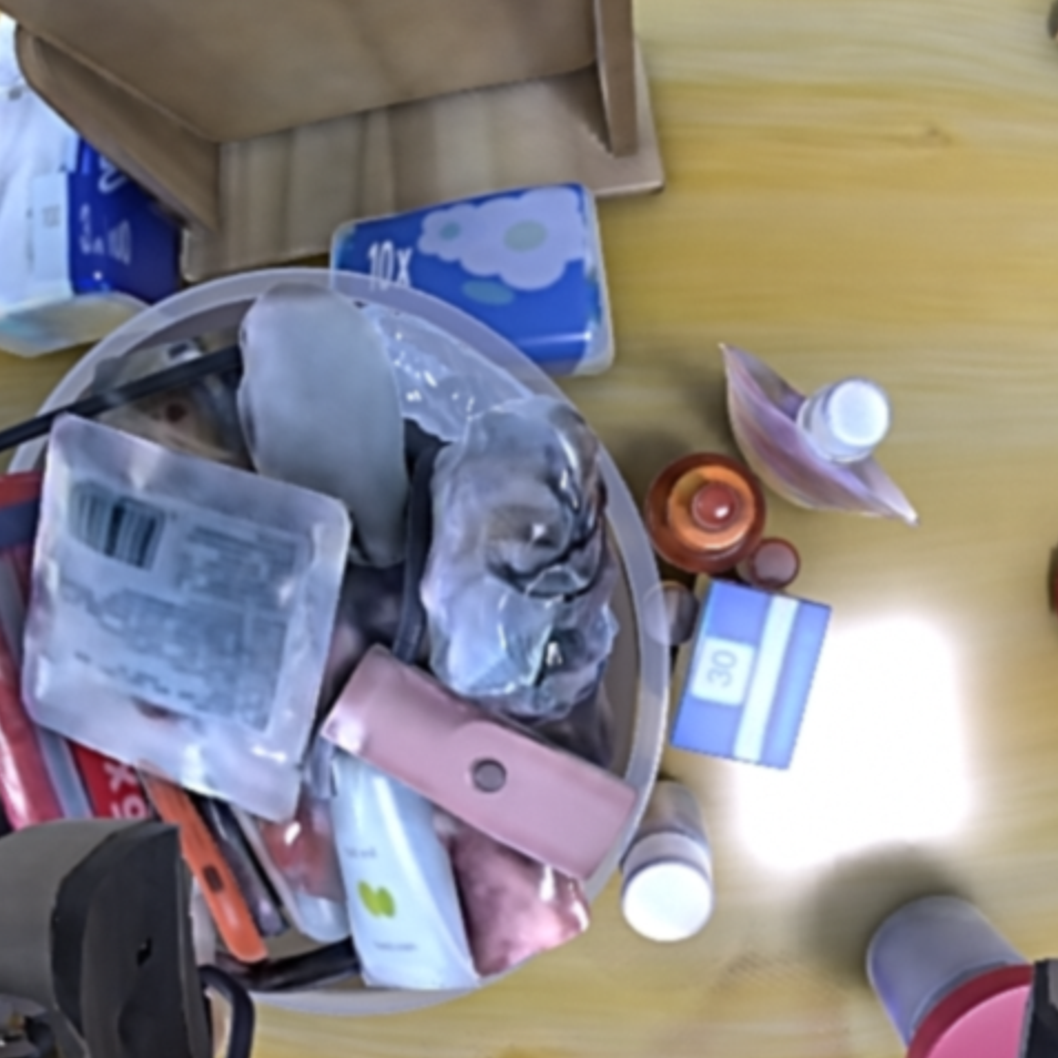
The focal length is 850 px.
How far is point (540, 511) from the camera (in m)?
0.21
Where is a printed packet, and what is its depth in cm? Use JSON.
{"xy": [207, 617], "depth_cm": 20.7}
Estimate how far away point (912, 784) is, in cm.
30.0
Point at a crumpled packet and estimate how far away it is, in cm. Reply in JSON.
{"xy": [526, 555], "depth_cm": 20.8}
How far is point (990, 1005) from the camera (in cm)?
19.8
